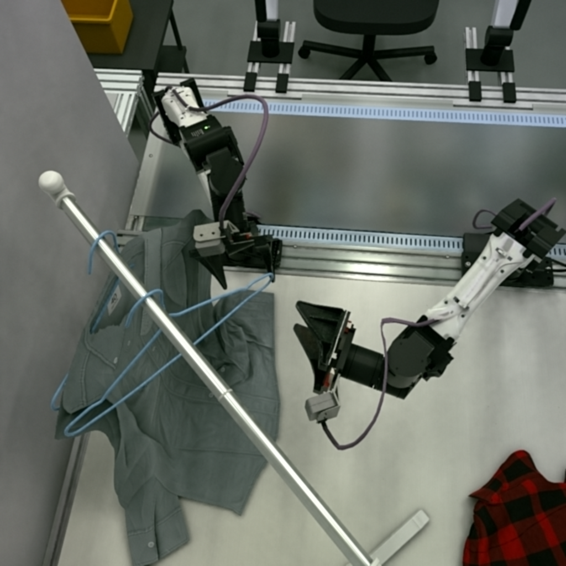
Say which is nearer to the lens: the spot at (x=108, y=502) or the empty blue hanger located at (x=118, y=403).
The empty blue hanger located at (x=118, y=403).

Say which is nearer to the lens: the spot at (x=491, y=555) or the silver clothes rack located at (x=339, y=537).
The silver clothes rack located at (x=339, y=537).

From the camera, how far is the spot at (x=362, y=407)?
1.117 m.

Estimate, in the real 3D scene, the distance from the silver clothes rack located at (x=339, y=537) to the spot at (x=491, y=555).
0.571 m.

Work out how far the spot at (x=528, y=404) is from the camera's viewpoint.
1.102 m.

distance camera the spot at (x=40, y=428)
1.021 m.

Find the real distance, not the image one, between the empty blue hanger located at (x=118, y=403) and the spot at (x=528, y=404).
0.817 m.

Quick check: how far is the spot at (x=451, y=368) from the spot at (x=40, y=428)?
0.843 m.

